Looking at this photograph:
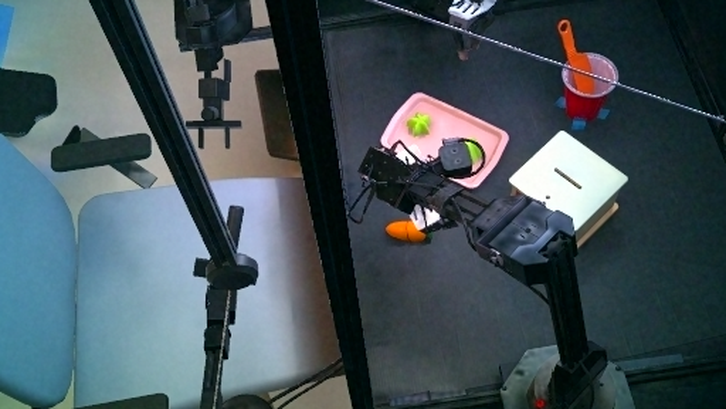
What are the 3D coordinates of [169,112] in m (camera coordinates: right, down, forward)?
(-0.132, -0.063, 0.594)

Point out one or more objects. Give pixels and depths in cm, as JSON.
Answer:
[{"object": "orange utensil", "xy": [574, 57], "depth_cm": 163.7}]

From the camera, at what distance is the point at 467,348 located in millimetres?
1491

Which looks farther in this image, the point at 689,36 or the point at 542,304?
the point at 689,36

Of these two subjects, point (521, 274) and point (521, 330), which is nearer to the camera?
point (521, 274)

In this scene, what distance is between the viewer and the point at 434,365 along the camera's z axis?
1.480 m

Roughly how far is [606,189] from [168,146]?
104.6 cm

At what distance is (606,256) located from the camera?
1.562 m

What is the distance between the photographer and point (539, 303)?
152.5 centimetres

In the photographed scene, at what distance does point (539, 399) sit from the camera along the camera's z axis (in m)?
1.327

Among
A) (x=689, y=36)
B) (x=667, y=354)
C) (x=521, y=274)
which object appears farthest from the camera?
(x=689, y=36)

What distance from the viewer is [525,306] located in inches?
59.99

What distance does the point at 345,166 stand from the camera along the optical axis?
1690 mm

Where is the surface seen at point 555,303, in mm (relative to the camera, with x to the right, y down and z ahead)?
(253, 130, 1144)

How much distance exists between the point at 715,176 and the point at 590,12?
1.487 ft

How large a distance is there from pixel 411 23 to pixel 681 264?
0.747m

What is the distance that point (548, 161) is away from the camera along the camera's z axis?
154.5cm

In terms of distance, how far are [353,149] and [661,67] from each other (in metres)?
0.649
